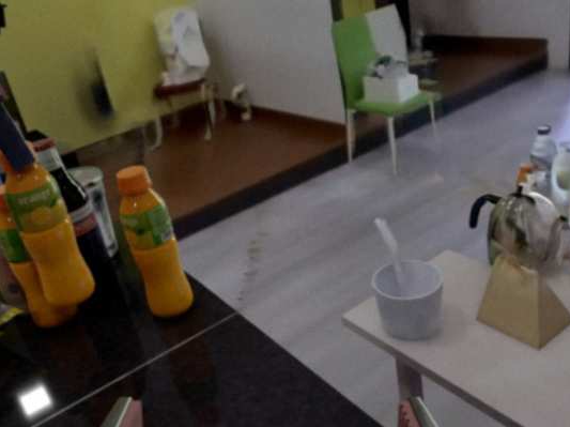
To be level with the orange juice bottle seen at 36,208, the gripper must still advance 34 centimetres.
Aiming the tool tip at the orange juice bottle seen at 36,208 without moving forward requires 21 centimetres left and 0 centimetres up.
From the look of it, point 117,380 is 55 centimetres from the camera.
Taken left-right from the claw, point 117,380 is located 15 centimetres left.
In the left-right direction, point 52,226 is displaced from the claw by 20 centimetres left.
Point 52,226 is at a depth of 54 centimetres.
